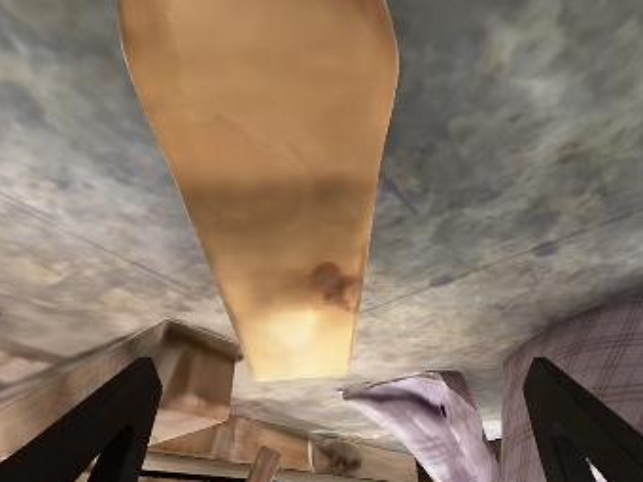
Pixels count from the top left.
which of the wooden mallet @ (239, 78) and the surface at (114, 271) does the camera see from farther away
the surface at (114, 271)
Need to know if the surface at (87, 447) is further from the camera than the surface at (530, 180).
no
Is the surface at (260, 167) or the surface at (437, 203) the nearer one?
the surface at (260, 167)
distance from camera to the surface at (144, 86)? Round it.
~3 in
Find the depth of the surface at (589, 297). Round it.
~11 in
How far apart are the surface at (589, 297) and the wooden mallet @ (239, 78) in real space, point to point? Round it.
~12 in
